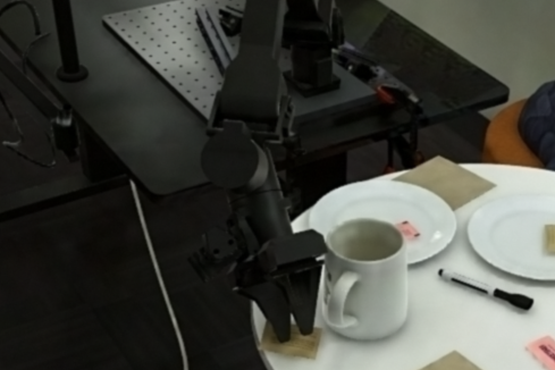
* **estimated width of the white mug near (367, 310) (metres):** 0.1
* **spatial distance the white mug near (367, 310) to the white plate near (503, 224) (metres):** 0.3
